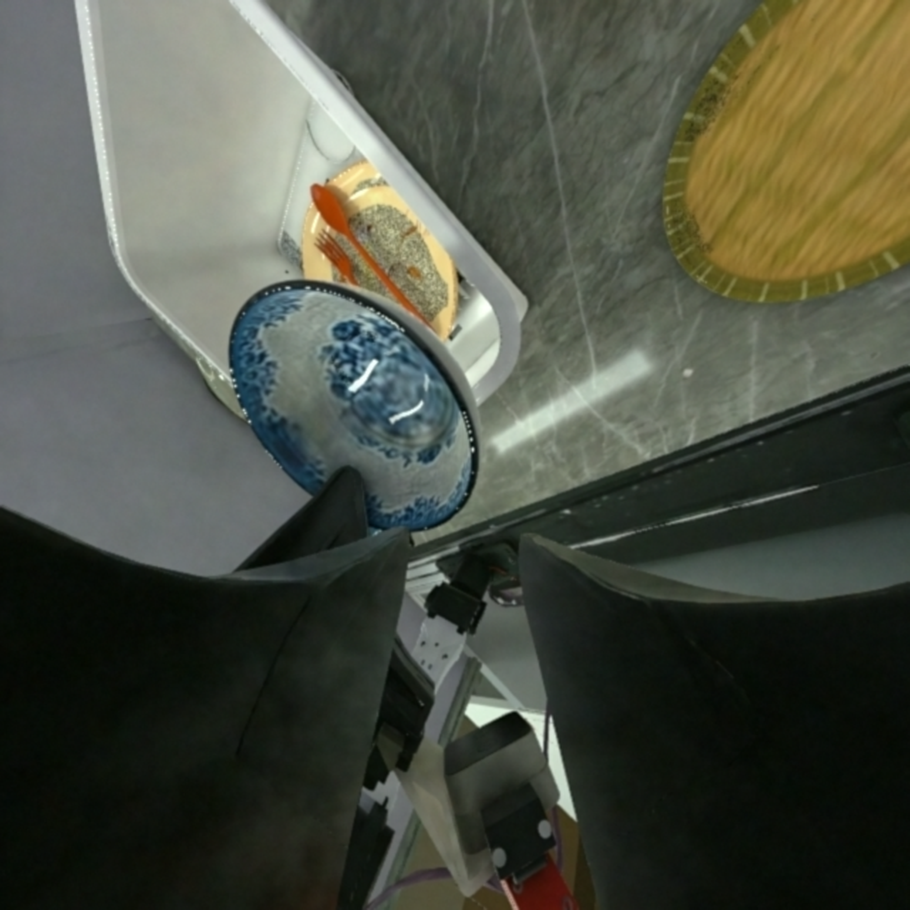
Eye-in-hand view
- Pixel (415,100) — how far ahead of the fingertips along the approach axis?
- 34.6cm in the pointing direction.
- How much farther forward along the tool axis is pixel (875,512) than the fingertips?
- That'd be 14.0cm.
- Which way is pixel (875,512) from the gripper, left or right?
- Going by the photo, right.
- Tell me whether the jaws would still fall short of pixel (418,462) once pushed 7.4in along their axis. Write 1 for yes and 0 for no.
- 0
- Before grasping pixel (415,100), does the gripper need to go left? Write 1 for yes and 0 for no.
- 1
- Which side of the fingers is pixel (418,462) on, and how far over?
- Roughly 2.4cm to the left for pixel (418,462).
